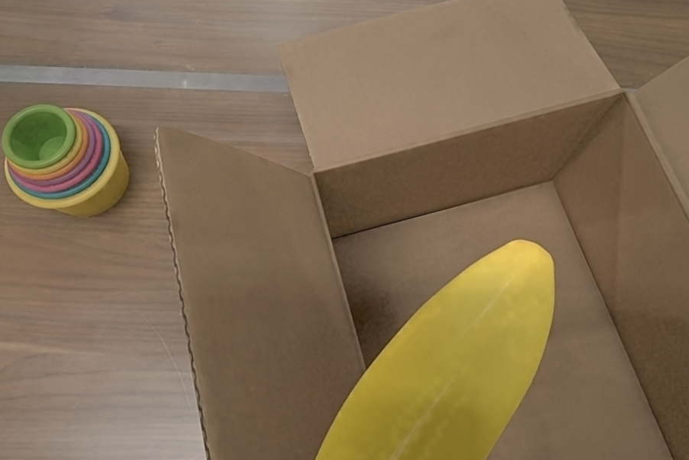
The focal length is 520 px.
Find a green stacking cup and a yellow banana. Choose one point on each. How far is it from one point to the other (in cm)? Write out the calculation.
Green stacking cup: pixel (54, 139), depth ≈ 40.5 cm
Yellow banana: pixel (422, 422), depth ≈ 12.0 cm
Gap in the image plane ≈ 28.1 cm
Depth gap = 40.5 - 12.0 = 28.5 cm
Distance = √(gap in the image plane² + depth gap²) = √(28.1² + 28.5²) = 40.0 cm
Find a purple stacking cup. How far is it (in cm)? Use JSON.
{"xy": [64, 179], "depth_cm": 38.0}
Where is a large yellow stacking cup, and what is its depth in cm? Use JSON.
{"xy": [81, 206], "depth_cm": 40.7}
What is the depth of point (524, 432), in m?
0.38
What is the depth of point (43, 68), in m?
0.48
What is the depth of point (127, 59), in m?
0.49
